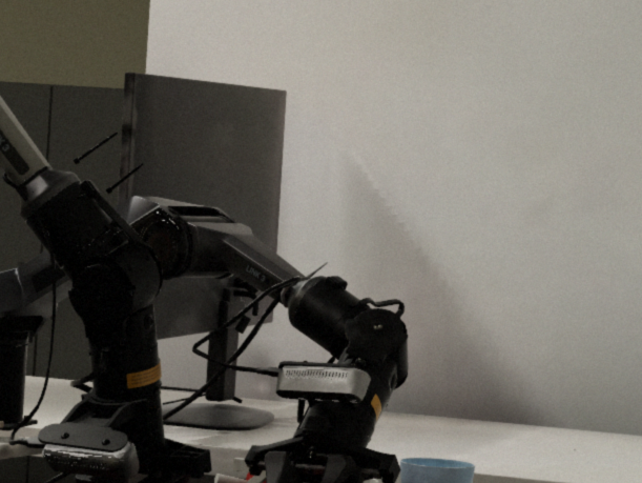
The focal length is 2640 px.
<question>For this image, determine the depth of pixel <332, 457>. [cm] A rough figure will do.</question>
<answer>231 centimetres.</answer>
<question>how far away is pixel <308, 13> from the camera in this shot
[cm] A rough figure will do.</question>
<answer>352 centimetres.</answer>
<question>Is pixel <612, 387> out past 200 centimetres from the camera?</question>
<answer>Yes.</answer>
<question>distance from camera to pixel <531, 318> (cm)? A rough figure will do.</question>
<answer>343 centimetres.</answer>
